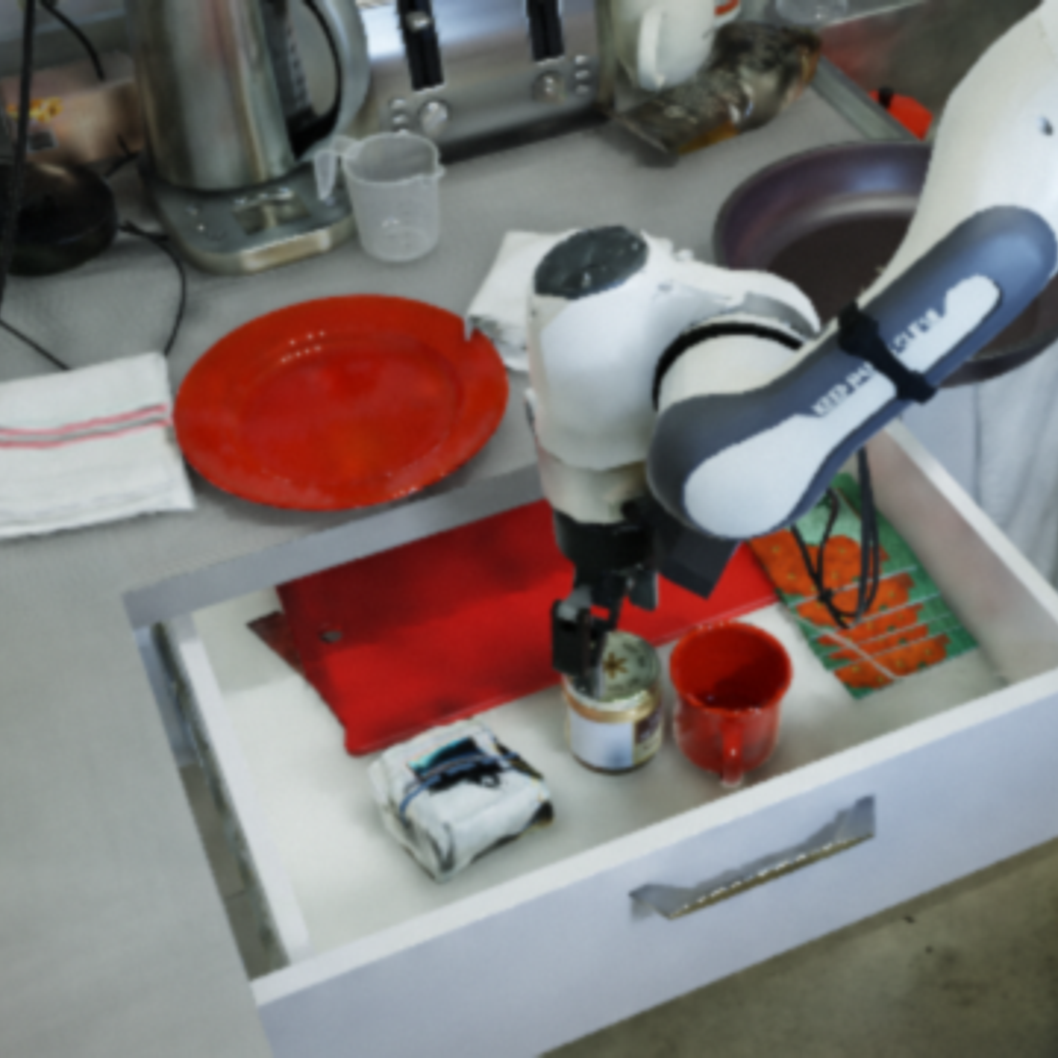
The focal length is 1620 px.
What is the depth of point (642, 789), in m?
1.224
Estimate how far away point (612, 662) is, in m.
1.198
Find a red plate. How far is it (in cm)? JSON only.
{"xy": [289, 371], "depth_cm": 130.7}
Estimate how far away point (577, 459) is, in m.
1.002
